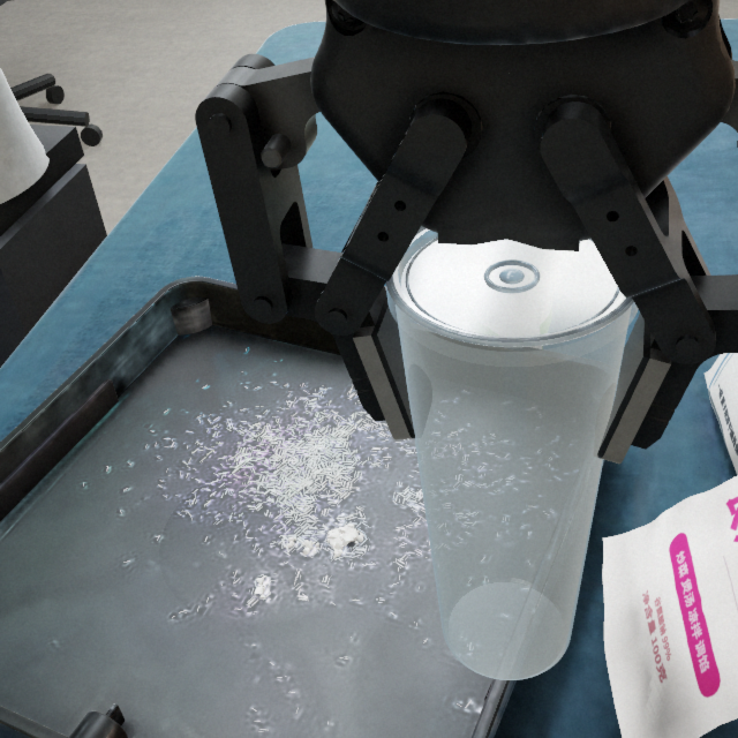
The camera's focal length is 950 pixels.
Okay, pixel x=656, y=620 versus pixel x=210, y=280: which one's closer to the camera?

Pixel x=656, y=620.

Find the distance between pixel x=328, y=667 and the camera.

Around 15.5 inches.

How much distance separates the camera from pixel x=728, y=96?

Around 7.1 inches.

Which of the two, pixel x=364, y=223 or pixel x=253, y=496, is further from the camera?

Pixel x=253, y=496.

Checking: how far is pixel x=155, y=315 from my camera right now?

Around 22.0 inches.

